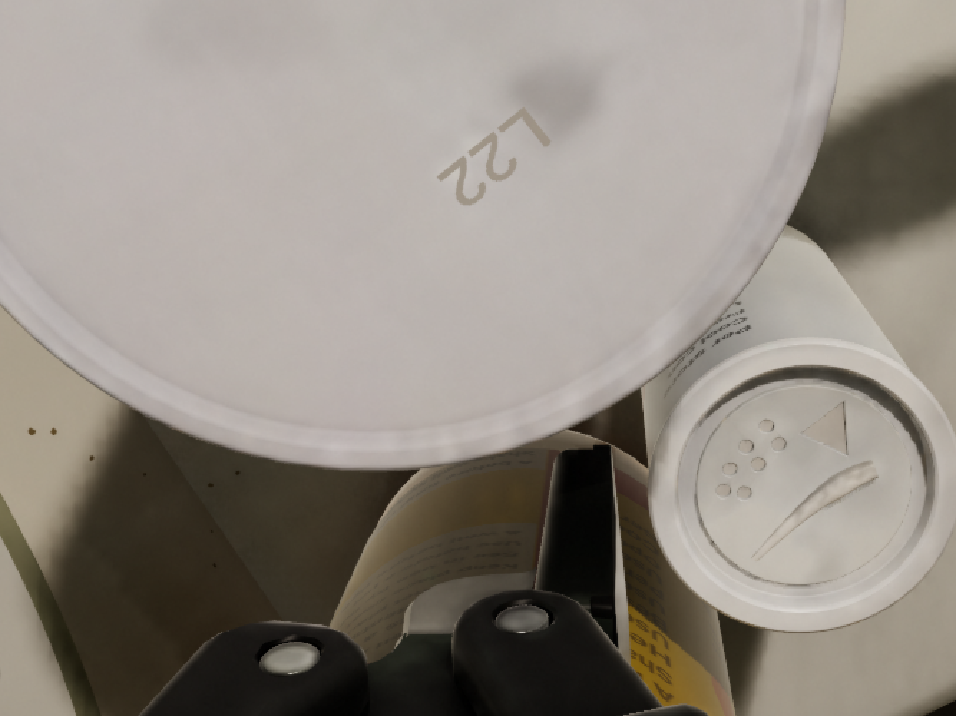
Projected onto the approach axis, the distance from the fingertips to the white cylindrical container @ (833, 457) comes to 2.1 cm.
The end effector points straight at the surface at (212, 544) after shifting 10.8 cm left and 5.3 cm down.
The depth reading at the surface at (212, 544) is 27.9 cm.
